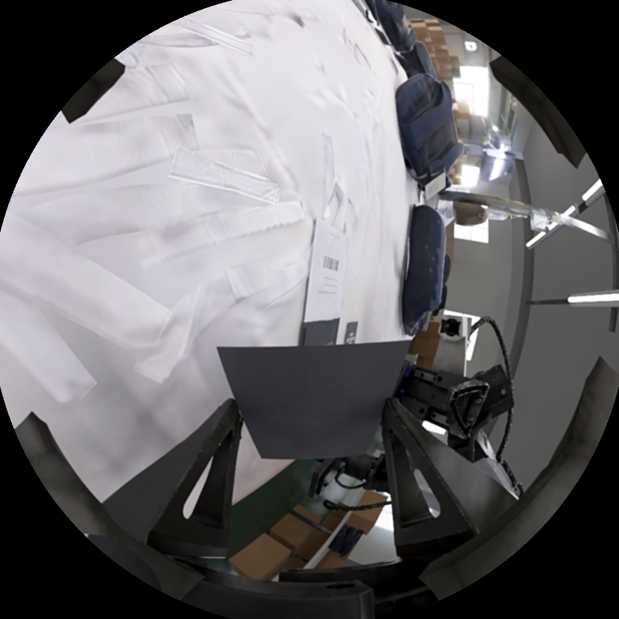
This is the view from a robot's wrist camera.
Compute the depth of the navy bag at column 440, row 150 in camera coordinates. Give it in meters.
Roughly 0.488 m.

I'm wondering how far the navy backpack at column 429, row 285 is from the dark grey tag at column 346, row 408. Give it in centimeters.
Roughly 53.7 cm.

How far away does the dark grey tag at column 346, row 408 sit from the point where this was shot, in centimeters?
Roughly 9.4 cm.

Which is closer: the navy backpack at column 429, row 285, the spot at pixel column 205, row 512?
The spot at pixel column 205, row 512.

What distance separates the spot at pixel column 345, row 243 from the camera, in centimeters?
Roughly 24.2 cm.

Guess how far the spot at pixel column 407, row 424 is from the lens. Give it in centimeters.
Roughly 7.0 cm.

